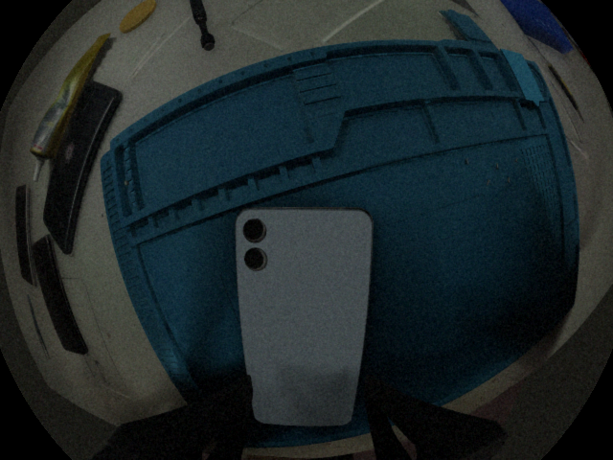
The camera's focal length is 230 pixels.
The gripper tips — how far from the black phone located at (61, 215)?
25.6cm
In the direction the gripper is pointing, how far off is the grey phone back cover located at (315, 355)?
2.7cm
How far should the fingers shift up or down, in the wrist frame, to be in line with the black screwdriver?
up 22.1cm
how much do we shift the wrist sideways to center the fingers on the black screwdriver
left 7.4cm
Which way to the spot at (207, 279) from the tool tip, left or right?
left
Moving forward 1cm along where it's aimed, does the hand stay short of the black screwdriver? (yes/no)
yes
